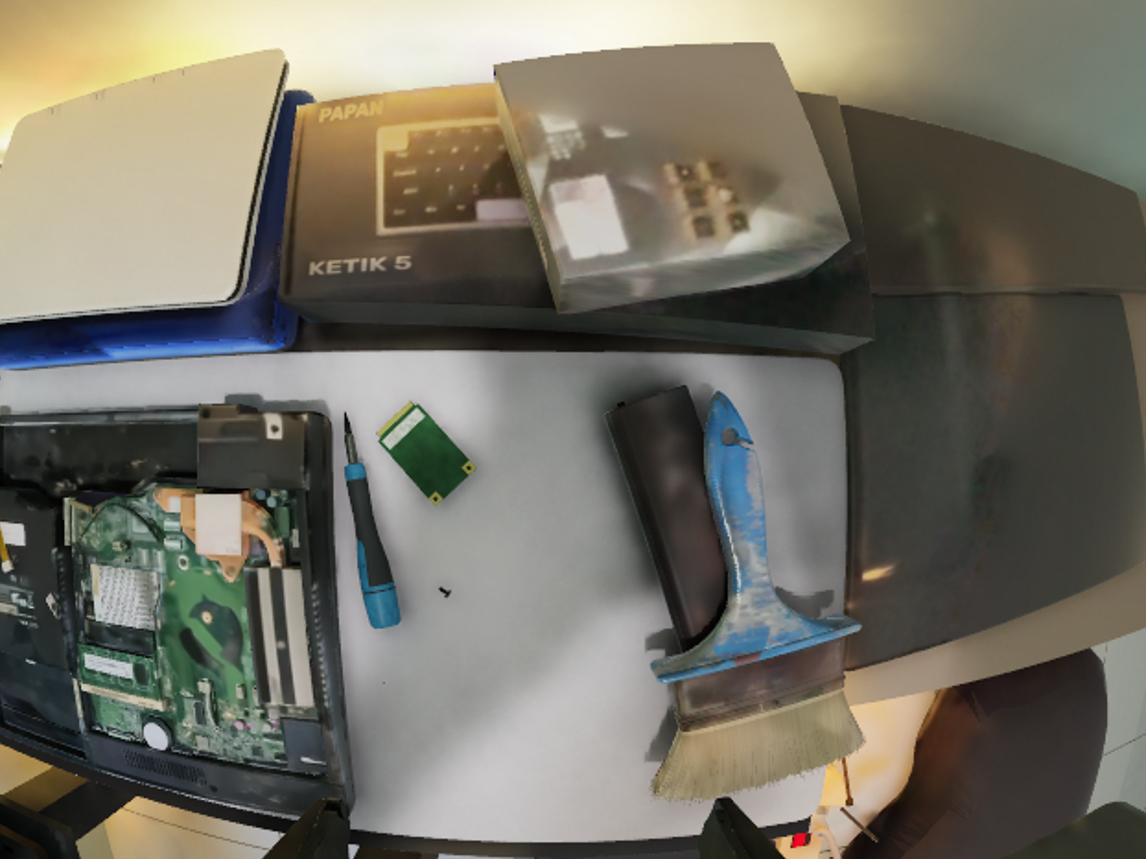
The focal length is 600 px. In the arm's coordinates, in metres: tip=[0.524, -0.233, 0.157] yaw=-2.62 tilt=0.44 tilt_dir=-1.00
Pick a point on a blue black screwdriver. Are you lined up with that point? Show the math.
Blue black screwdriver: at (374, 592)
Where the gripper would land: (537, 604)
Gap right in the image ≈ -0.083 m
Gap up in the image ≈ 0.008 m
Image right, in the arm's axes = (cos(yaw), sin(yaw)) = (cos(-2.62), sin(-2.62)) = (-0.867, -0.498)
Image up, in the arm's axes = (-sin(yaw), cos(yaw)) = (0.498, -0.867)
Move = gap right × image right + gap up × image up = -0.083 × (-0.867, -0.498) + 0.008 × (0.498, -0.867) = (0.076, 0.034) m
New position = tip + move = (0.524, -0.233) + (0.076, 0.034) = (0.600, -0.199) m
Distance to move = √(0.076² + 0.034²) = 0.083 m
Lined up (within 0.02 m)? 0.083 ≥ 0.02, so no
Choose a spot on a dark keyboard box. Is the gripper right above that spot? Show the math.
Dark keyboard box: at (413, 190)
Where the gripper would land: (537, 604)
Gap right in the image ≈ -0.062 m
Gap up in the image ≈ 0.212 m
Image right, in the arm's axes = (cos(yaw), sin(yaw)) = (cos(-2.62), sin(-2.62)) = (-0.867, -0.498)
Image up, in the arm's axes = (-sin(yaw), cos(yaw)) = (0.498, -0.867)
Move = gap right × image right + gap up × image up = -0.062 × (-0.867, -0.498) + 0.212 × (0.498, -0.867) = (0.159, -0.153) m
New position = tip + move = (0.524, -0.233) + (0.159, -0.153) = (0.683, -0.386) m
Distance to move = √(0.159² + (-0.153)²) = 0.221 m
Lined up (within 0.02 m)? 0.221 ≥ 0.02, so no
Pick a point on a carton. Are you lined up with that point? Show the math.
Carton: at (684, 179)
Where the gripper would land: (537, 604)
Gap right in the image ≈ 0.062 m
Gap up in the image ≈ 0.188 m
Image right, in the arm's axes = (cos(yaw), sin(yaw)) = (cos(-2.62), sin(-2.62)) = (-0.867, -0.498)
Image up, in the arm's axes = (-sin(yaw), cos(yaw)) = (0.498, -0.867)
Move = gap right × image right + gap up × image up = 0.062 × (-0.867, -0.498) + 0.188 × (0.498, -0.867) = (0.040, -0.194) m
New position = tip + move = (0.524, -0.233) + (0.040, -0.194) = (0.564, -0.427) m
Distance to move = √(0.040² + (-0.194)²) = 0.198 m
Lined up (within 0.02 m)? 0.198 ≥ 0.02, so no
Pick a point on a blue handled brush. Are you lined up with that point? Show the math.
Blue handled brush: at (745, 719)
Where the gripper would land: (537, 604)
Gap right in the image ≈ 0.106 m
Gap up in the image ≈ -0.057 m
Image right, in the arm's axes = (cos(yaw), sin(yaw)) = (cos(-2.62), sin(-2.62)) = (-0.867, -0.498)
Image up, in the arm's axes = (-sin(yaw), cos(yaw)) = (0.498, -0.867)
Move = gap right × image right + gap up × image up = 0.106 × (-0.867, -0.498) + (-0.057) × (0.498, -0.867) = (-0.120, -0.003) m
New position = tip + move = (0.524, -0.233) + (-0.120, -0.003) = (0.404, -0.236) m
Distance to move = √((-0.120)² + (-0.003)²) = 0.120 m
Lined up (within 0.02 m)? 0.120 ≥ 0.02, so no
